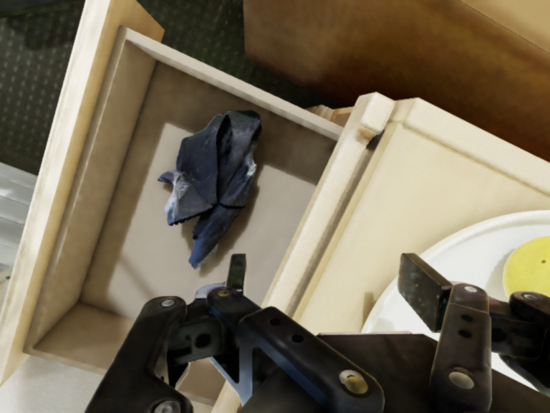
Q: Is the crumpled dark cloth located at x=204, y=177 nearer the camera than the spot at pixel x=302, y=279, or is it the reverse?
A: Looking at the crumpled dark cloth located at x=204, y=177 and the spot at pixel x=302, y=279, what sits nearer the lens is the spot at pixel x=302, y=279.
Q: What distance separates the spot at pixel x=416, y=177 from the camera?
A: Along the camera's viewing axis, the spot at pixel x=416, y=177 is 0.228 m out.
Q: For the spot at pixel x=226, y=368 and the spot at pixel x=501, y=17, which is farther from the camera?
A: Between the spot at pixel x=226, y=368 and the spot at pixel x=501, y=17, the one lying at greater depth is the spot at pixel x=501, y=17.
Q: Find the depth of the spot at pixel x=442, y=117.
A: The spot at pixel x=442, y=117 is at a depth of 0.214 m.
Q: between the spot at pixel x=434, y=84 and the spot at pixel x=520, y=174 which is further from camera
A: When the spot at pixel x=434, y=84 and the spot at pixel x=520, y=174 are compared by camera distance, the farther is the spot at pixel x=434, y=84.
Q: I want to know how far the spot at pixel x=434, y=84 is from the crumpled dark cloth located at x=204, y=177.
A: The straight-line distance between the spot at pixel x=434, y=84 and the crumpled dark cloth located at x=204, y=177 is 0.303 m.
